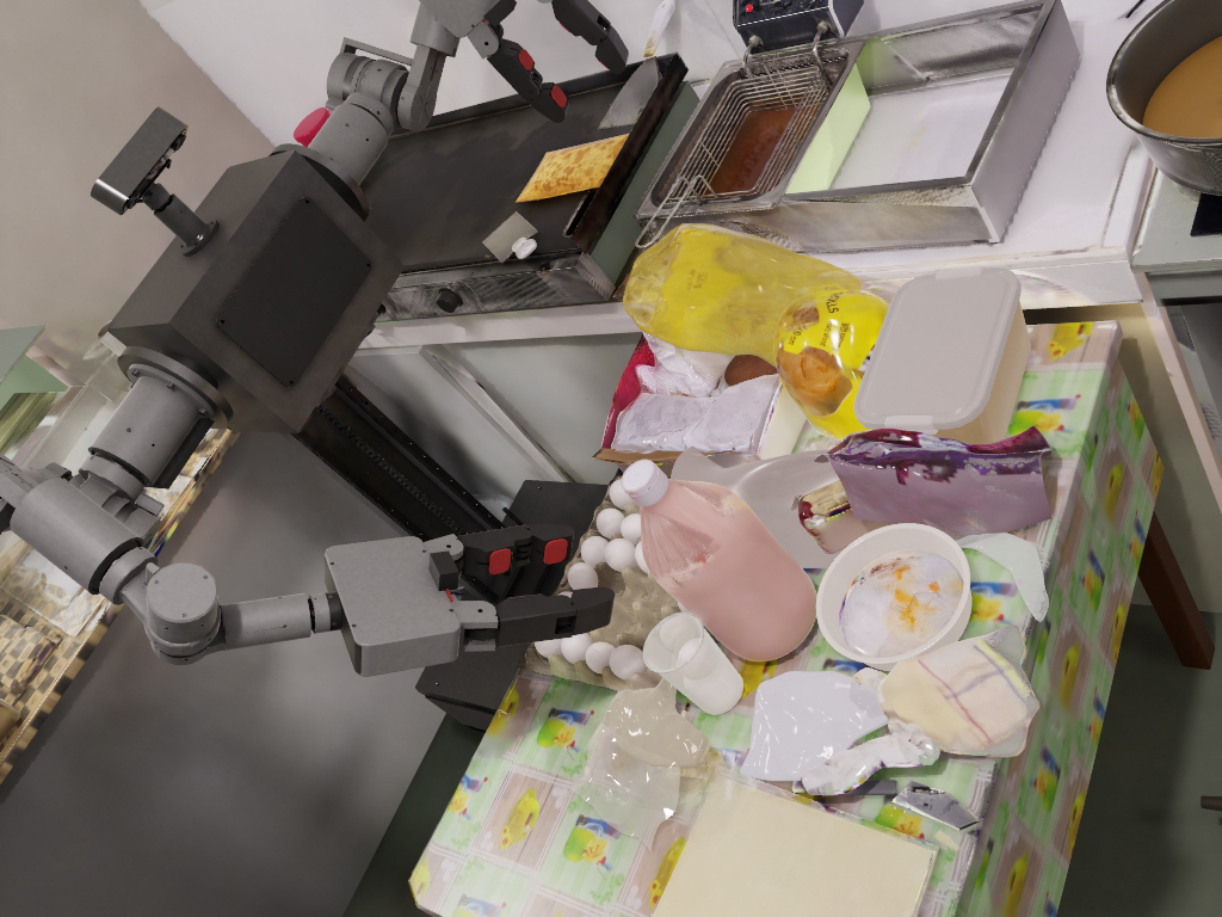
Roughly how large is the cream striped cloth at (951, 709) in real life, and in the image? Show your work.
Real size ≈ 15.0 cm
Endpoints: (889, 730), (1030, 684)
Size in pixels = √((1030 - 889)² + (730 - 684)²) = 148 px
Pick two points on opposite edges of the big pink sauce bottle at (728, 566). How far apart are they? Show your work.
Real size ≈ 12.7 cm
Endpoints: (686, 608), (767, 530)
Size in pixels = √((767 - 686)² + (608 - 530)²) = 112 px
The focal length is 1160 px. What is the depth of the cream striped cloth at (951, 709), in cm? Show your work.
Distance = focal length × real size / size in pixels = 1160 × 15.0 / 148 = 117.6 cm
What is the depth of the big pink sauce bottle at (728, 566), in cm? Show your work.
Distance = focal length × real size / size in pixels = 1160 × 12.7 / 112 = 131.5 cm
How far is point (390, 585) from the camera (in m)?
1.283
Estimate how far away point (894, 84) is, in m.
1.746
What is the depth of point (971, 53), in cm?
163.3
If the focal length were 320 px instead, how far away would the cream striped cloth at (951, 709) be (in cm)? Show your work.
Distance = focal length × real size / size in pixels = 320 × 15.0 / 148 = 32.4 cm
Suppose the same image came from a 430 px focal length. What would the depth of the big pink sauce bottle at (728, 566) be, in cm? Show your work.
Distance = focal length × real size / size in pixels = 430 × 12.7 / 112 = 48.8 cm
